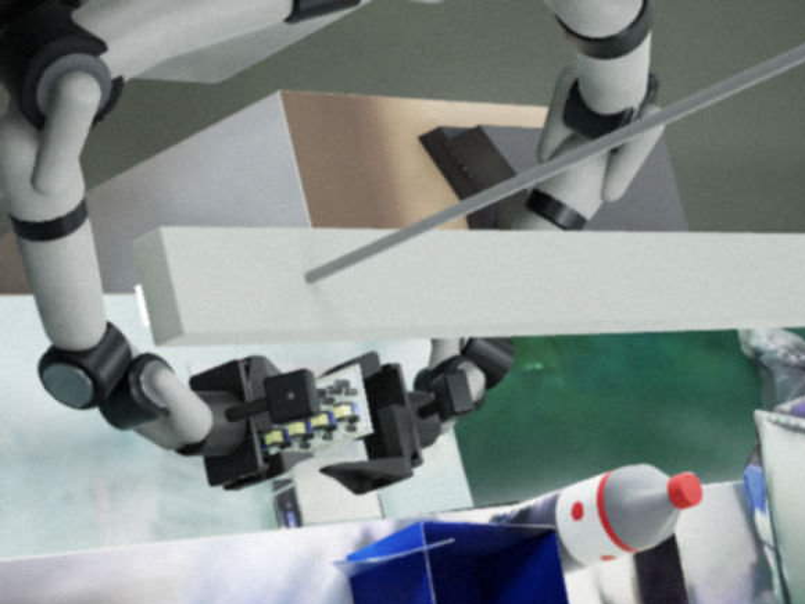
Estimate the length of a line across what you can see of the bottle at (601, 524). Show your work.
True span ≈ 6.8 cm
Edges: (586, 480), (613, 559)
Span in the image = √((613 − 586)² + (559 − 480)²) = 83 px
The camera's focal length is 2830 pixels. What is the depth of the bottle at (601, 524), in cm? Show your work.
Distance from the camera = focal length × true span / span in the image = 2830 × 6.8 / 83 = 231.9 cm
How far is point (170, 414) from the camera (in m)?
2.428
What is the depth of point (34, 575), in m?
2.013
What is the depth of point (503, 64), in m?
4.552
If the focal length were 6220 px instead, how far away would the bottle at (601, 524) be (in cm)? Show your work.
Distance from the camera = focal length × true span / span in the image = 6220 × 6.8 / 83 = 509.6 cm
